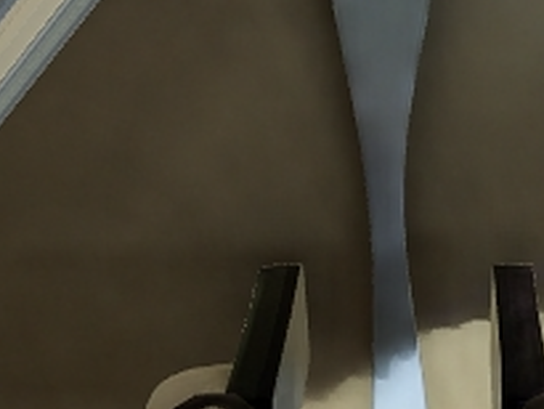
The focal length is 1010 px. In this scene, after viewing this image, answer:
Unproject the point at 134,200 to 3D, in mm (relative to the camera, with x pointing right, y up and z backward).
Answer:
(-25, 1, -192)

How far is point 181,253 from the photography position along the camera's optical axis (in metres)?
0.20

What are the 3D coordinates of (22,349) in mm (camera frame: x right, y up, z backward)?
(-48, -28, -211)

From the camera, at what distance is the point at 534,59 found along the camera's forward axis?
168 mm

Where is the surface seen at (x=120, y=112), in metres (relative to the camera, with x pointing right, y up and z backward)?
(-0.026, 0.016, -0.183)

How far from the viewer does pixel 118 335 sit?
8.14 inches

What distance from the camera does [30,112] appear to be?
0.19m

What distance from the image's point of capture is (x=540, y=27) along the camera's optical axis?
16.5 cm

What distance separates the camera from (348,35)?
0.17 metres

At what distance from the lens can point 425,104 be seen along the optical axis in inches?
6.88

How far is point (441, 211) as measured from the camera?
0.605ft

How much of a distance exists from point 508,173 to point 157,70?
0.212ft

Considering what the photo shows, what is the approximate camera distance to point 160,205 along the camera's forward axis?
0.19m
